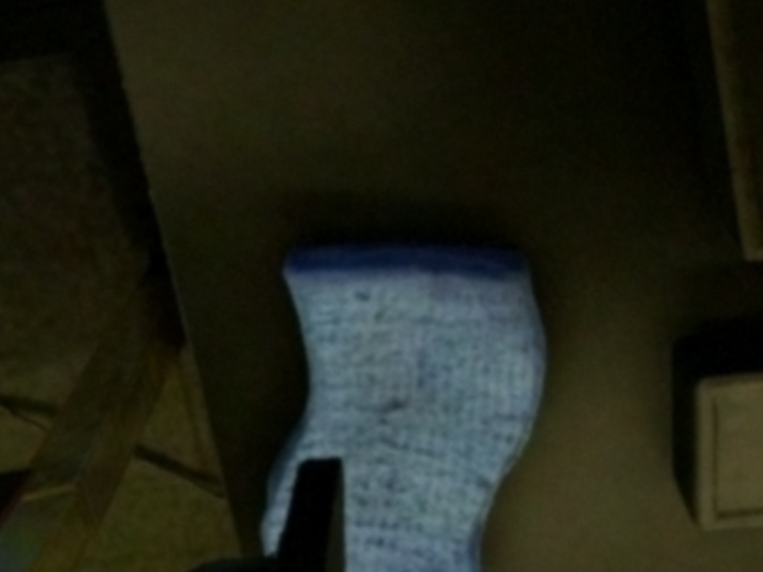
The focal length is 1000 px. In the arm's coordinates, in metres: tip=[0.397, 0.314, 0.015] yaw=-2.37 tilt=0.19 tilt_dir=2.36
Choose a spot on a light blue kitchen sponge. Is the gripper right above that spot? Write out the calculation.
Light blue kitchen sponge: at (467, 376)
Going straight down, the gripper lands at: (534, 233)
Error right in the image ≈ -0.018 m
Error up in the image ≈ -0.033 m
Image right, in the arm's axes = (cos(yaw), sin(yaw)) = (cos(-2.37), sin(-2.37)) = (-0.717, -0.697)
Image up, in the arm's axes = (-sin(yaw), cos(yaw)) = (0.697, -0.717)
Move = error right * image right + error up * image up = -0.018 * (-0.717, -0.697) + (-0.033) * (0.697, -0.717) = (-0.010, 0.036) m
Goal = tip + move = (0.397, 0.314) + (-0.010, 0.036) = (0.387, 0.350) m
Length of the move = sqrt((-0.010)^2 + 0.036^2) = 0.037 m
Lined up (within 0.02 m)? 0.037 >= 0.02, so no
